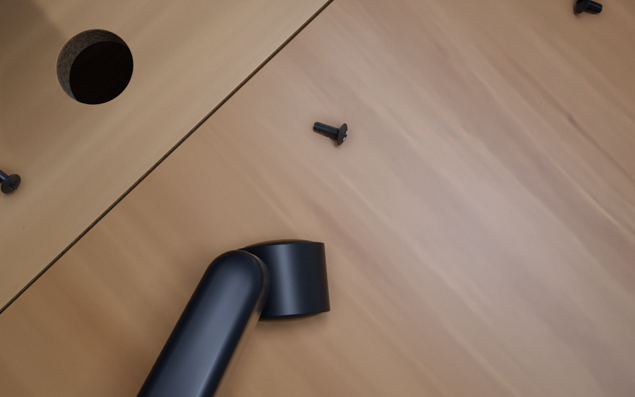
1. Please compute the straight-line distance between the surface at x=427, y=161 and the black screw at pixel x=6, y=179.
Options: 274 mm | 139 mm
274 mm
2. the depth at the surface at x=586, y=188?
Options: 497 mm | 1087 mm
497 mm
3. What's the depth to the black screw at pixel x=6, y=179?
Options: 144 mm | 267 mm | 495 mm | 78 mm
495 mm
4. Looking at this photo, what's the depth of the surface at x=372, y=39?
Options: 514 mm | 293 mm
514 mm
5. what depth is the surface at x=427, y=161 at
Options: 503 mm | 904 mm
503 mm
